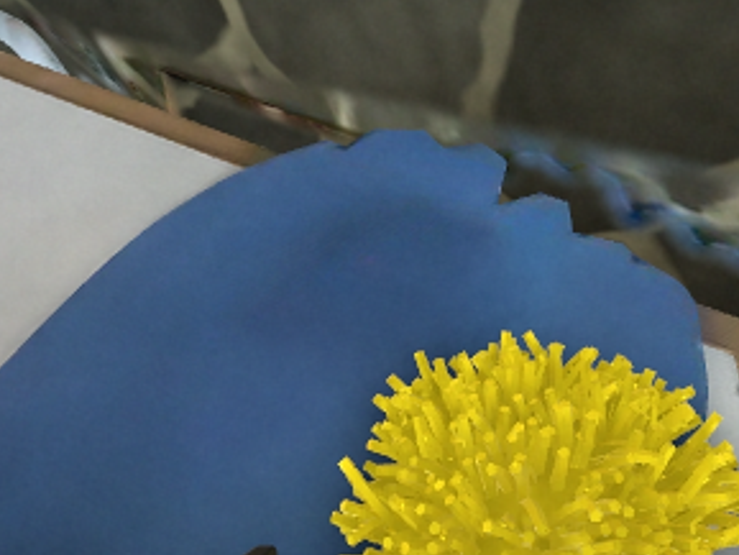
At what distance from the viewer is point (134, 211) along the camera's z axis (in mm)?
254

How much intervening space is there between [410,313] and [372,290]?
17 millimetres

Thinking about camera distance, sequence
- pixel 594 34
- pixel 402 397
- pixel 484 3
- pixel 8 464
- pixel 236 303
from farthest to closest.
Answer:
pixel 484 3 > pixel 594 34 > pixel 236 303 > pixel 8 464 > pixel 402 397

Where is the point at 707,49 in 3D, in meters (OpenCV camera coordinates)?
(0.152, -0.103, 0.262)

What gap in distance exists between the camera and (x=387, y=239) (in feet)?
0.735

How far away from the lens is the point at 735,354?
0.582 ft

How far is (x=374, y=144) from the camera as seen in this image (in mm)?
261

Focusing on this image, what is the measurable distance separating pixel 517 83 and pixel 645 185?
9.1 centimetres

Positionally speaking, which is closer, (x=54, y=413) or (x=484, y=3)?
(x=54, y=413)

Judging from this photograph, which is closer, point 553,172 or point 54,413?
point 54,413

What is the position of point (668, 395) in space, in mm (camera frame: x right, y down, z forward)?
(76, 30, 143)

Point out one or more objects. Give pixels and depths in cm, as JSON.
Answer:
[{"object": "yellow pompom", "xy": [568, 540], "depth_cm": 11.2}]

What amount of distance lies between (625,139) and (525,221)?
0.135 meters

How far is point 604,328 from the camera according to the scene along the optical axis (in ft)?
0.609

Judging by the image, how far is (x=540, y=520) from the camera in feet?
0.369

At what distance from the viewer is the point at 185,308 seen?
21.6cm

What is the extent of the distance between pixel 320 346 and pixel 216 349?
0.108 ft

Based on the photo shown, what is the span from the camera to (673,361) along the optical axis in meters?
0.174
